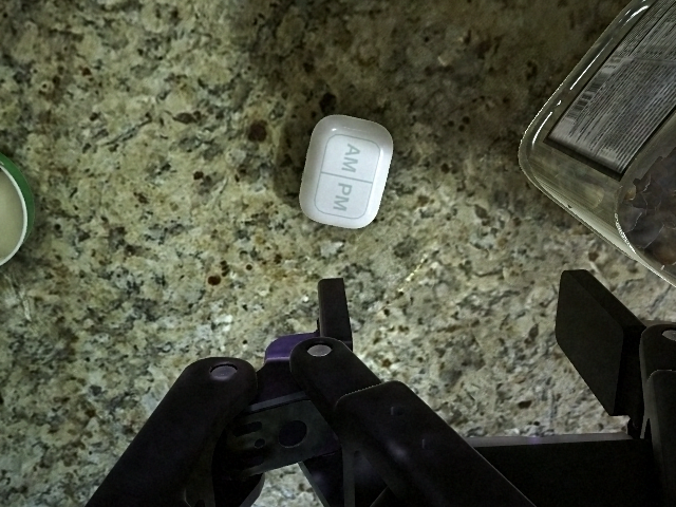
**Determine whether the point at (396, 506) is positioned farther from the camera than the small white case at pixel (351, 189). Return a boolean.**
False

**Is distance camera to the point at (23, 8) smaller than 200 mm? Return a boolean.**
False

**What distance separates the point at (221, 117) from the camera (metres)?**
0.332

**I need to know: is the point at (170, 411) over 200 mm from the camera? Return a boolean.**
False

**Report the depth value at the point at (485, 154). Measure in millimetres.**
347

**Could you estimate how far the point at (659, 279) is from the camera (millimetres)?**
380

